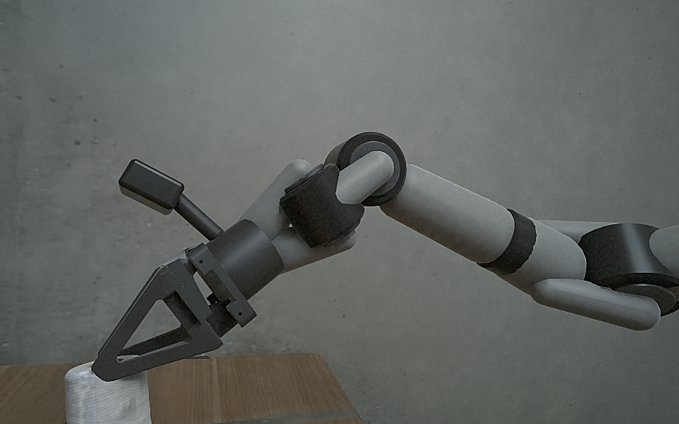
Looking at this photo, what's the depth of the surface at (226, 375)? -> 74.2 cm
depth of the surface at (537, 240) -> 39.6 cm
The surface at (590, 327) vs the surface at (28, 399): is the first one farther from the camera? -> yes
camera to the surface at (311, 29) distance pls -> 79.6 cm
Which is further off, the surface at (69, 277) or the surface at (486, 161)? -> the surface at (486, 161)
